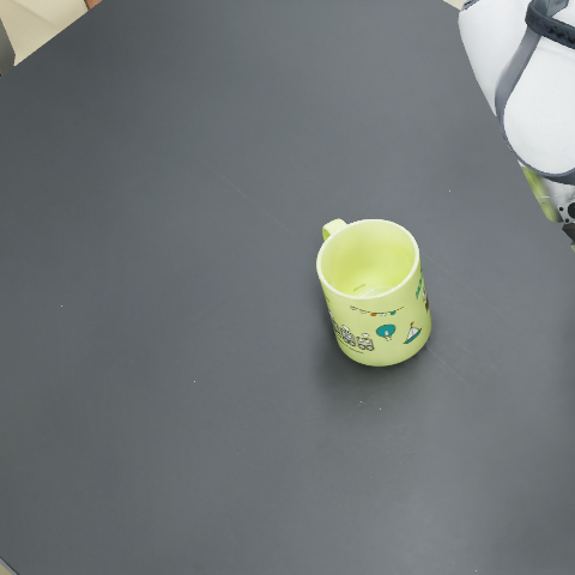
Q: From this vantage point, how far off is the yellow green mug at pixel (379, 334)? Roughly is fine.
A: 5 ft.
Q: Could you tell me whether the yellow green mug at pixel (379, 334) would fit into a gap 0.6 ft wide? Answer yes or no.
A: Yes.
